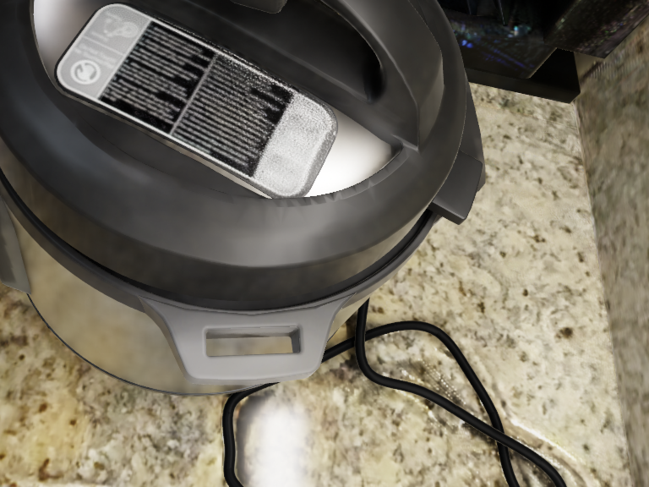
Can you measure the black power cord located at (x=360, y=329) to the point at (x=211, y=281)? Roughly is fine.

10 inches.

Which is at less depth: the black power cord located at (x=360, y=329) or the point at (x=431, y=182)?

The point at (x=431, y=182).

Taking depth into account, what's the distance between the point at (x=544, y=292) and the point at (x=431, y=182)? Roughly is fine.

13 inches.

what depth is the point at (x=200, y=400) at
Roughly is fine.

18 inches.

